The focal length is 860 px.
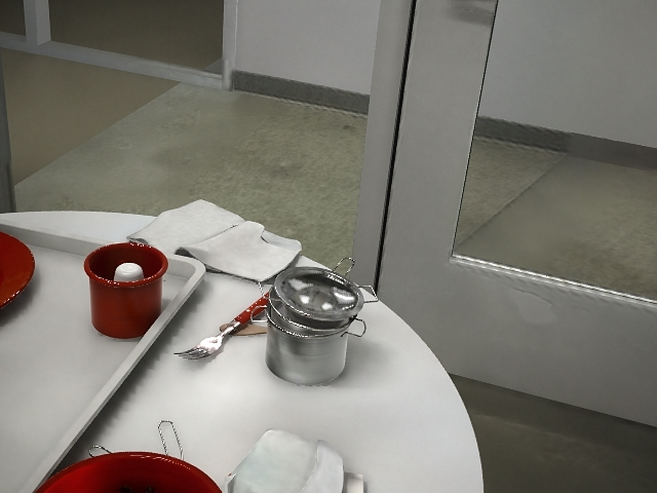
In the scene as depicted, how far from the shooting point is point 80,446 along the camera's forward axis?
830 millimetres

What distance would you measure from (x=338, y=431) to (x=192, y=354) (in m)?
0.191

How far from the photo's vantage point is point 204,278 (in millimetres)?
1114

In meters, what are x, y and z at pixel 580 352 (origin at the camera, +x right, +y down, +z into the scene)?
(0.603, 0.254, 2.044)

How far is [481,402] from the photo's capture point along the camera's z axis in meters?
2.116

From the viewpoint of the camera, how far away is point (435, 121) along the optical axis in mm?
1899

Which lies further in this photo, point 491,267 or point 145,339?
point 491,267

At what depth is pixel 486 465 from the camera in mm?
1918

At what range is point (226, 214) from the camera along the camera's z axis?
3.990 feet

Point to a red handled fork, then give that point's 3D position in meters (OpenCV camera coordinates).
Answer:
(210,344), at (-0.133, 0.111, 0.979)

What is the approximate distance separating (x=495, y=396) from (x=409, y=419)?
4.241 ft

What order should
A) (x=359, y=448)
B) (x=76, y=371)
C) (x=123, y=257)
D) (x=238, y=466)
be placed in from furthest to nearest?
(x=123, y=257), (x=76, y=371), (x=359, y=448), (x=238, y=466)

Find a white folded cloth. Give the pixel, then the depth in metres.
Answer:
(191, 231), 1.167 metres

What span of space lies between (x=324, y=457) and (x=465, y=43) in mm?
1214

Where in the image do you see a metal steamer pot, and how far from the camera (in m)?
(307, 319), 0.902 m

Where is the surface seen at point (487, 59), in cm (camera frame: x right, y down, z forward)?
(33.7, -39.8, 181.8)

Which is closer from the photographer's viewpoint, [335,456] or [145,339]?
[335,456]

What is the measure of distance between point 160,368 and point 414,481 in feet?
1.003

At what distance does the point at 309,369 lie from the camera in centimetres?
92.6

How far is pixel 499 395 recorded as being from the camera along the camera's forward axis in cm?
214.3
